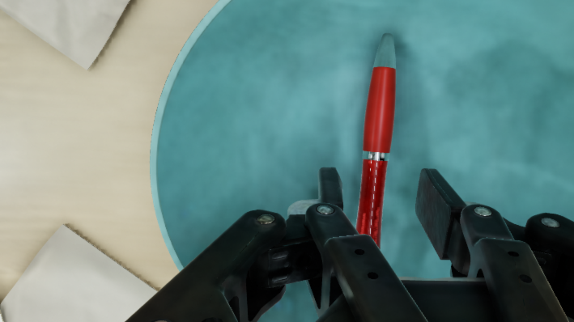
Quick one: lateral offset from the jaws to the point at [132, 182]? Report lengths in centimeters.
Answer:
12.2 cm left
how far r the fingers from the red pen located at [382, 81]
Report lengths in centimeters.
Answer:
4.5 cm
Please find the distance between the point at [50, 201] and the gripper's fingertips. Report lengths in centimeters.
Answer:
17.6 cm
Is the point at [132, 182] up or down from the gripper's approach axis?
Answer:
down
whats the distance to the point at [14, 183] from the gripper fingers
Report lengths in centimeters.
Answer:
19.0 cm
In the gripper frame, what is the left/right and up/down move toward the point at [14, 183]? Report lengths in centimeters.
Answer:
18.5 cm left; 1.6 cm down
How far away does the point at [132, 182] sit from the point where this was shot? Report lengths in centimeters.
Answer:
21.2 cm
